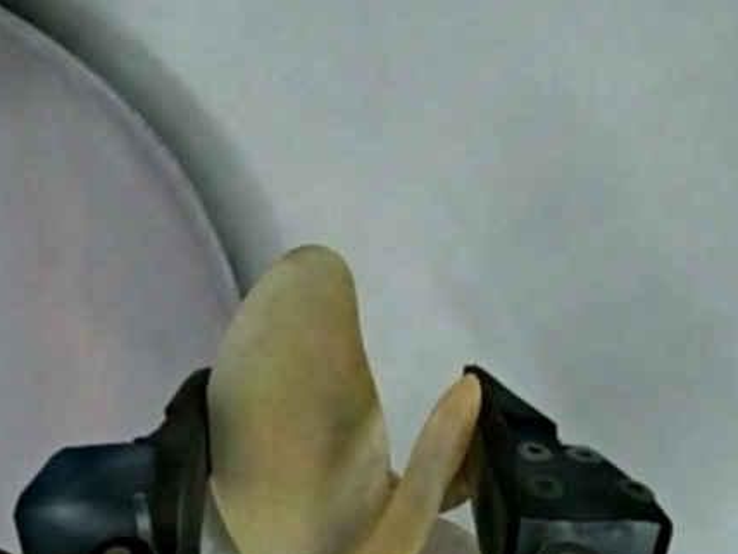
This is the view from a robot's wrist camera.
Would you say the surface at 418,138 or the peeled banana at pixel 321,530 is farther from the camera?
=> The surface at 418,138.
please estimate depth for the surface at 559,266
=> 30.0 cm.
Can you see whether the surface at 292,434 or the surface at 181,25 is farther from the camera?
=> The surface at 181,25.
How far back from the lens is the surface at 33,71?
=> 26.8 cm.
From this vantage point, how far off is the surface at 123,402?
=> 30.8 cm.
